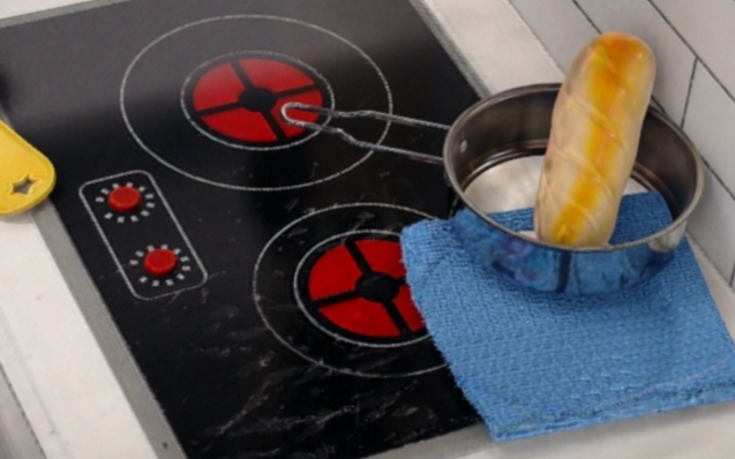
(1) What's the camera's distance to the bread at [589, 103]? Give it in centimetres. Roughly is fine.
Solution: 94 centimetres.
(2) I'd like the distance from the camera to the silver pot at [519, 126]. Give it in centimetres. Roughly is fine.
Solution: 98 centimetres.
(3) Where along the depth axis is the spot at pixel [540, 351], counting from the camera? Give it in centimetres. Roughly is fine.
Solution: 90 centimetres.
(4) How far away from the viewer does the spot at pixel [330, 192] sit? Give it in centimetres. Roughly is fine.
Solution: 96 centimetres.
(5) Looking at this photo, what's the depth of the spot at pixel [30, 383]? Give it in centimetres. Roughly is fine.
Solution: 88 centimetres.
(6) From this vantage point, how far off is the spot at pixel [560, 13]? Give it in centimetres. Roughly is fine.
Solution: 103 centimetres.
